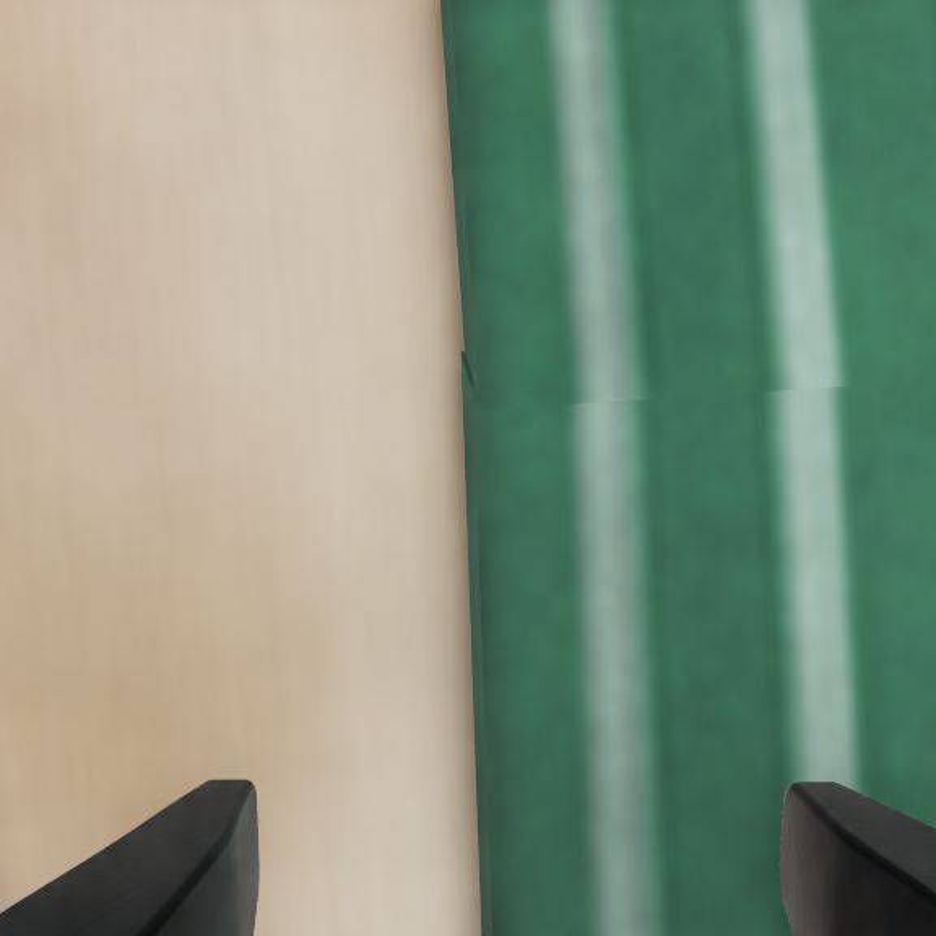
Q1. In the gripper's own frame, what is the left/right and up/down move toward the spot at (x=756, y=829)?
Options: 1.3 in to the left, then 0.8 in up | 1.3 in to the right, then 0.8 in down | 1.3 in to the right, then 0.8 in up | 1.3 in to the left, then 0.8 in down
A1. 1.3 in to the right, then 0.8 in down

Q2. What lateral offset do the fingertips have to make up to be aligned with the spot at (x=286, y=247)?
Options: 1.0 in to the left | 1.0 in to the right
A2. 1.0 in to the left

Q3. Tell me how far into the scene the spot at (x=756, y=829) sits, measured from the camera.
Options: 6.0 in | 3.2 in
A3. 6.0 in

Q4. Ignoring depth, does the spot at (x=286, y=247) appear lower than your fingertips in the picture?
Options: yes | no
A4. no

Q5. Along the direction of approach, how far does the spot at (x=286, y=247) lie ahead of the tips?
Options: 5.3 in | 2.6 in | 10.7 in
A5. 2.6 in

